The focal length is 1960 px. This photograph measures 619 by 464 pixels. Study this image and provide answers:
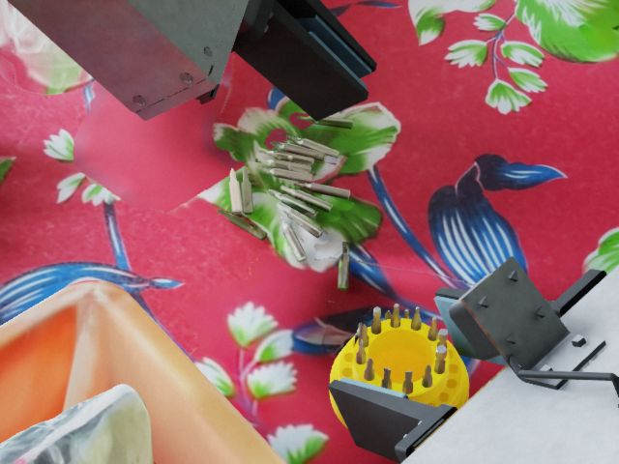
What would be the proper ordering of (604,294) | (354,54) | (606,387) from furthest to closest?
(354,54) → (604,294) → (606,387)

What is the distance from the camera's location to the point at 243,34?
0.799 meters

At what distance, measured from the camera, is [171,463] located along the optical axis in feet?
2.438

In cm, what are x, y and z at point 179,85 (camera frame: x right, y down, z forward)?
(-5.1, -5.7, 76.8)

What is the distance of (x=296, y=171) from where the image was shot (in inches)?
33.76

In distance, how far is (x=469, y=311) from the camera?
2.253ft

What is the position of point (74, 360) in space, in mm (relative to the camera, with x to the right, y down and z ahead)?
(-89, 49, 746)

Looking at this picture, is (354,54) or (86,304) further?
(354,54)

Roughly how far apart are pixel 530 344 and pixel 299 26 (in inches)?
7.92

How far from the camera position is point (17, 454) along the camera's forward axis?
677mm

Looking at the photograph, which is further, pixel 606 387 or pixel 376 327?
pixel 376 327

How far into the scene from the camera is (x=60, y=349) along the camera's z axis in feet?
2.419

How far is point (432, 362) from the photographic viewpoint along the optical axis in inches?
30.49

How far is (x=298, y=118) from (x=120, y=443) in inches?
9.04

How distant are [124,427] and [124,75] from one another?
0.490 ft

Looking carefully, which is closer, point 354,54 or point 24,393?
point 24,393

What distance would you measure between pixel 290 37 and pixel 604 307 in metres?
0.195

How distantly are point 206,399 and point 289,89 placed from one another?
0.640 ft

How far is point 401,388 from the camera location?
29.96 inches

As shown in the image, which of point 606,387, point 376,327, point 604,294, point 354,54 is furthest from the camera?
point 354,54

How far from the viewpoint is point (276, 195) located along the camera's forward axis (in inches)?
33.49

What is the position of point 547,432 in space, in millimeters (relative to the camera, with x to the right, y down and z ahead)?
(80, 67, 656)

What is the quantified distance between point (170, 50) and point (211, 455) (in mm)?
158
